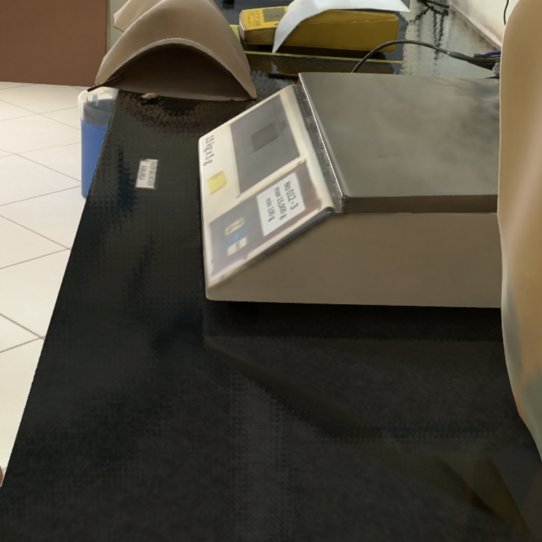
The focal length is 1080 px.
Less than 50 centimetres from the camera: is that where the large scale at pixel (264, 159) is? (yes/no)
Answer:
no
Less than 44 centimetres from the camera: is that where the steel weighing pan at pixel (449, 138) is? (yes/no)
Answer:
no
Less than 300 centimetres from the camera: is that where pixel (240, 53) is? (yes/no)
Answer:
yes
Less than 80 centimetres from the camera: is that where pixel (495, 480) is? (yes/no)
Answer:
yes
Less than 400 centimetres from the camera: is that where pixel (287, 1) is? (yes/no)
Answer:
yes
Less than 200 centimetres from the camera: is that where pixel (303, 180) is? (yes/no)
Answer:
yes
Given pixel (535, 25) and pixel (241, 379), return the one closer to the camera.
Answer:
pixel (535, 25)
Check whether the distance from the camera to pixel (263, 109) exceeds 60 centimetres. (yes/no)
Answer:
yes
